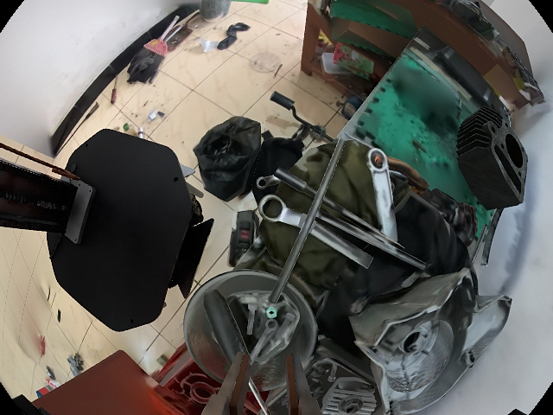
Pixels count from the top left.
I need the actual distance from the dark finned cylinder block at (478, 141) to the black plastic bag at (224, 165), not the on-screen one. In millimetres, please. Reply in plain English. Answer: The black plastic bag at (224, 165) lies at a distance from the dark finned cylinder block at (478, 141) of about 686 mm.
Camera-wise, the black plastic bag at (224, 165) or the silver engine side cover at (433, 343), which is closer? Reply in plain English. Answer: Depth-wise, of the black plastic bag at (224, 165) and the silver engine side cover at (433, 343), the nearer is the silver engine side cover.
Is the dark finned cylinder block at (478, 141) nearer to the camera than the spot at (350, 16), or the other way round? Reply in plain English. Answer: Between the spot at (350, 16) and the dark finned cylinder block at (478, 141), the lens is nearest to the dark finned cylinder block at (478, 141).
